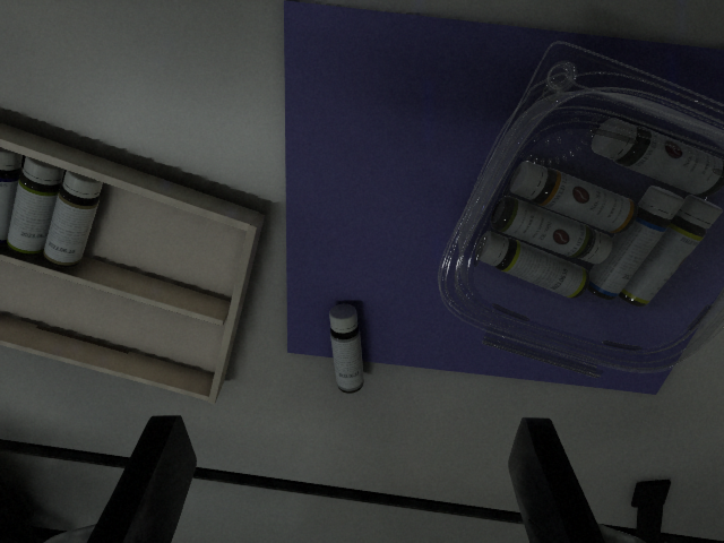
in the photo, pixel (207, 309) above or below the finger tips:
above
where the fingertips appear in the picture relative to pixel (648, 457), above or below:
above
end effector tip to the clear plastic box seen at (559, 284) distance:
177 millimetres
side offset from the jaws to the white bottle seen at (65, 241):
205 millimetres left
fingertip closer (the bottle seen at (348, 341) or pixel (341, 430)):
the bottle seen at (348, 341)
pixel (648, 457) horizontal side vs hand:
right
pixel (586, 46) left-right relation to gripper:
right
